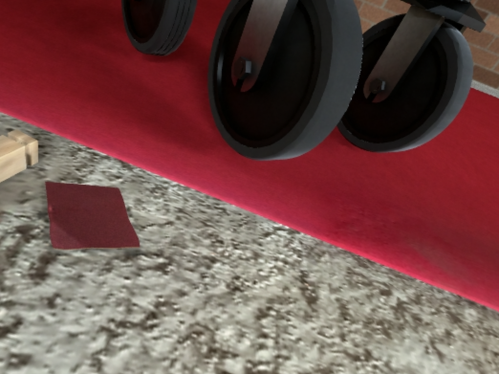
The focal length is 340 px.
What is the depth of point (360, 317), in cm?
30.3
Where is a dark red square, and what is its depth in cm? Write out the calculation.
Pixel: (99, 214)
Opposite edges: (48, 215), (127, 214)
Size in pixels = √((127 - 48)² + (215 - 214)²) = 79 px
True size ≈ 6.5 cm
Distance from the camera = focal length · true size / size in pixels = 340 · 6.5 / 79 = 28.0 cm
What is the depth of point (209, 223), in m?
0.337
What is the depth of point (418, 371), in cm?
27.7
